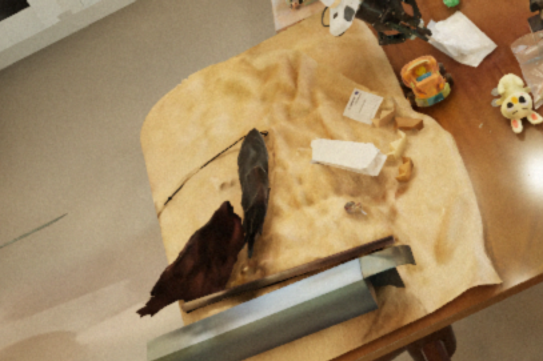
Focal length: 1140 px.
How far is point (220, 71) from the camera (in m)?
2.680
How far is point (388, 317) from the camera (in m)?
2.038
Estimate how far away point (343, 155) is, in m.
2.268
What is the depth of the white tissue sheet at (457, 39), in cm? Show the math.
True size ≈ 8.9 cm
Edge pixels: (445, 53), (472, 24)
Size in pixels = √((472 - 445)² + (53 - 24)²) = 40 px
Depth = focal length · true size / size in pixels = 1140 · 8.9 / 40 = 253.7 cm
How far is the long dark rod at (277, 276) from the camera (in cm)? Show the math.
True size ≈ 44.2 cm
Edge pixels: (181, 309), (394, 237)
Size in pixels = √((394 - 181)² + (309 - 237)²) = 225 px
Depth = focal length · true size / size in pixels = 1140 · 44.2 / 225 = 223.9 cm
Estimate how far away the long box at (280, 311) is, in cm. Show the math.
True size ≈ 9.7 cm
Edge pixels: (273, 291), (292, 340)
Size in pixels = √((292 - 273)² + (340 - 291)²) = 53 px
Depth = focal length · true size / size in pixels = 1140 · 9.7 / 53 = 208.6 cm
